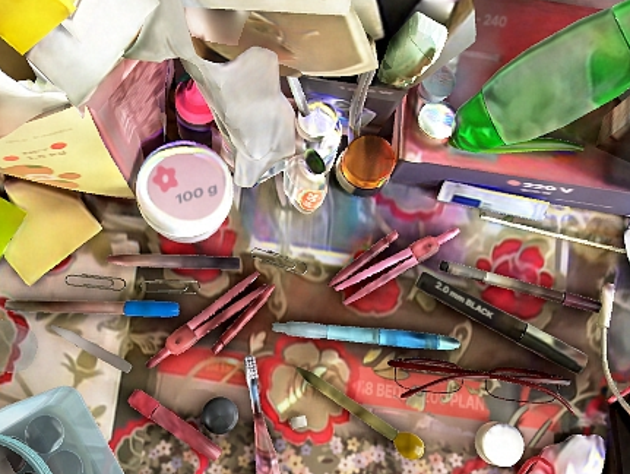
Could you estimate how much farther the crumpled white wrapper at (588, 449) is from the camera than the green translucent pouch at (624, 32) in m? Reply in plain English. That's about 0.085 meters.
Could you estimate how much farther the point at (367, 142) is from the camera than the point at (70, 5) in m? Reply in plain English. That's about 0.218 meters.
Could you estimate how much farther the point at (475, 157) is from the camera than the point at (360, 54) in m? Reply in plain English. That's about 0.117 meters.
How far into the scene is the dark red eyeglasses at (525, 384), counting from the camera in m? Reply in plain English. Maybe 0.538 meters.
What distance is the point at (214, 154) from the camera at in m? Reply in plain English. It's 0.531 meters away.
